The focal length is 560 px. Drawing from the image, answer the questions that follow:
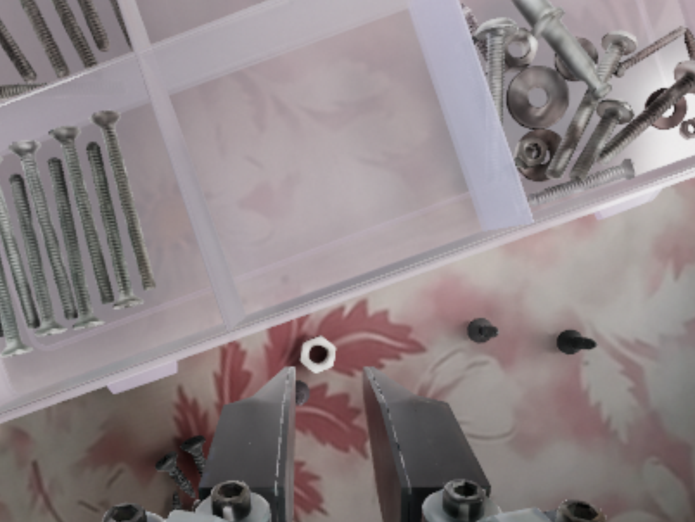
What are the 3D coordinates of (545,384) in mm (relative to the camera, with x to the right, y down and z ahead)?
(61, 41, 182)

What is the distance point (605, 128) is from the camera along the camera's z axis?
180mm

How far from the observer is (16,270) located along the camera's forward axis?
0.533ft

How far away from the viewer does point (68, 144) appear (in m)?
0.17

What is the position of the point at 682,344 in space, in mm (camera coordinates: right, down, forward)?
(104, 28, 188)

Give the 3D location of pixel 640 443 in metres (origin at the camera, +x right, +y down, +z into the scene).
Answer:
(0.092, 0.060, 0.183)

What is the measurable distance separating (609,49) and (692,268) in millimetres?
72

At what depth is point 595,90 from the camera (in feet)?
0.58

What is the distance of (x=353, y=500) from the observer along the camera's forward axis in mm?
173

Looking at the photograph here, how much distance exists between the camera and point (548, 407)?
18.2cm

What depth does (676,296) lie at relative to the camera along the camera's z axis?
18.9cm

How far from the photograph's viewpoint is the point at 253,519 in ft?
0.22

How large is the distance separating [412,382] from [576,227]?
0.232ft

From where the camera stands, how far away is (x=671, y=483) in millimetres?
183

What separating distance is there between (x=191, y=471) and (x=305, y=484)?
3.7 centimetres
